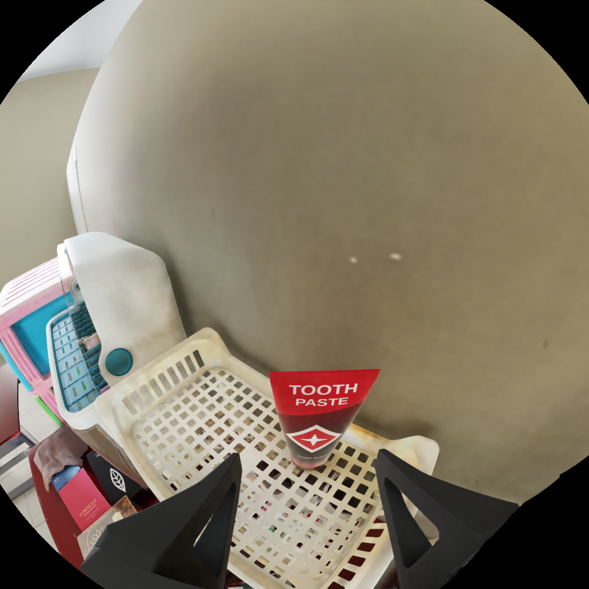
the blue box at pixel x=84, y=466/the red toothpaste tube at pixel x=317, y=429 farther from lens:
The blue box.
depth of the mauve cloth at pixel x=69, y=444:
326 mm.
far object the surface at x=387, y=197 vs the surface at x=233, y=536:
The surface at x=233, y=536.
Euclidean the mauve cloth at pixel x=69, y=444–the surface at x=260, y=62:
794 mm.
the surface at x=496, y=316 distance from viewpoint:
103 mm.
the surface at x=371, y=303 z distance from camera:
153 mm.
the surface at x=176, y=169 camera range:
224 mm.
